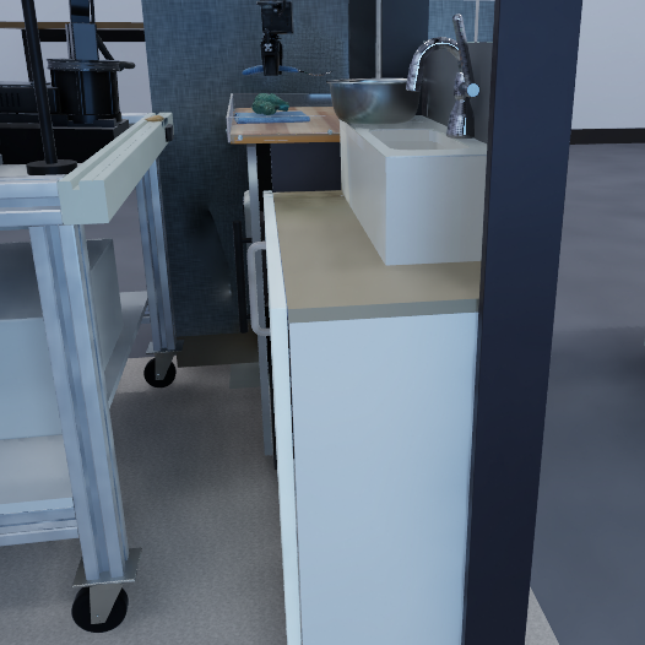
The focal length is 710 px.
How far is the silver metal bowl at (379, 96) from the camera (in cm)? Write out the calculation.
Physical size ≈ 10.3 cm
Edges: (332, 101), (419, 101)
Apparent size = 419 − 332 = 87 px
Distance = focal length × physical size ÷ apparent size = 710 × 10.3 ÷ 87 = 84.1 cm
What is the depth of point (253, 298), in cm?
92.0
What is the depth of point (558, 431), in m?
1.244
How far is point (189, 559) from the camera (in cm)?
93.3
